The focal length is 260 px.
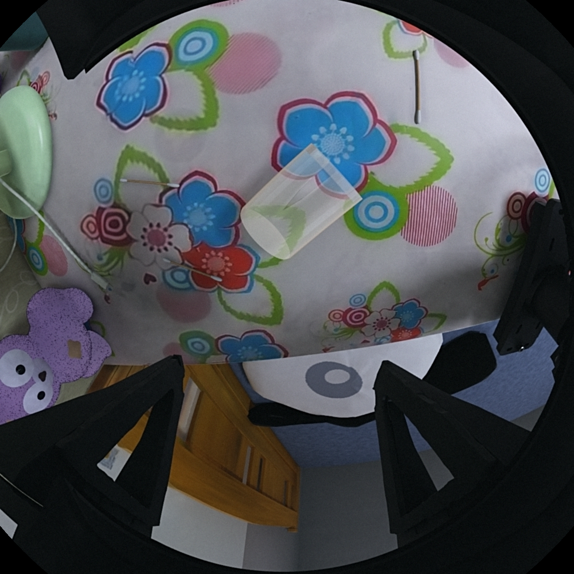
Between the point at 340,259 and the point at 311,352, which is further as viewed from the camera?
the point at 311,352

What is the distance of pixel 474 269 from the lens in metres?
0.23

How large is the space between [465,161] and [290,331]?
251 millimetres

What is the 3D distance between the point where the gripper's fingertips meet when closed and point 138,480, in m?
0.07

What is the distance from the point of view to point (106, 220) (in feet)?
0.72

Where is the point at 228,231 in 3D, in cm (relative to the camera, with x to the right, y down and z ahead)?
(-5.3, -5.0, 22.4)

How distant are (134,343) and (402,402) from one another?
14.29 inches

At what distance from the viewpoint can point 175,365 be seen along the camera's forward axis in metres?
0.09

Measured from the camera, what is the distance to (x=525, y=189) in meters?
0.17

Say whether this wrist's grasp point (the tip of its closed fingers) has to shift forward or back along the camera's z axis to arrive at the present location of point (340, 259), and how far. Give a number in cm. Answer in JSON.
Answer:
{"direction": "forward", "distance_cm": 13.7}

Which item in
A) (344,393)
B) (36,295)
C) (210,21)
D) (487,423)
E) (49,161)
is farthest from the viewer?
(344,393)

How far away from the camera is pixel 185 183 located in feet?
0.66

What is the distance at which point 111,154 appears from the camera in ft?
0.59

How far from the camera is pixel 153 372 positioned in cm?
7.5

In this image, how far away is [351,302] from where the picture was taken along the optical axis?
0.852ft

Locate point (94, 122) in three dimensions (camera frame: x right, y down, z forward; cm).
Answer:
(-18.3, -15.7, 16.1)

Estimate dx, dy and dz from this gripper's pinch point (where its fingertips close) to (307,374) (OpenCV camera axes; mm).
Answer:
(57, 197, 558)

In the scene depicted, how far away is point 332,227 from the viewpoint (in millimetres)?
217

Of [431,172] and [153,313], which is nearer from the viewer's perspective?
[431,172]

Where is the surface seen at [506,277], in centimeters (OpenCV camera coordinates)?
(26.1, -1.1, 22.8)

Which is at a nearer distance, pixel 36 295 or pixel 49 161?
pixel 49 161

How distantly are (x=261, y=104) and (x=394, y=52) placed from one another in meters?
0.12

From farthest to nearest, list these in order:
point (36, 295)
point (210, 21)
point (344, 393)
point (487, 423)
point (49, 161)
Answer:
point (344, 393), point (36, 295), point (49, 161), point (210, 21), point (487, 423)

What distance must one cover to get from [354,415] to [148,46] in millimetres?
996

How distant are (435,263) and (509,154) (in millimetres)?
141

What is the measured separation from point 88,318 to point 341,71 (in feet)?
1.32

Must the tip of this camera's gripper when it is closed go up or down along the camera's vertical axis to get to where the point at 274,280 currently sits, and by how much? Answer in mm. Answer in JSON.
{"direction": "up", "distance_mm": 41}
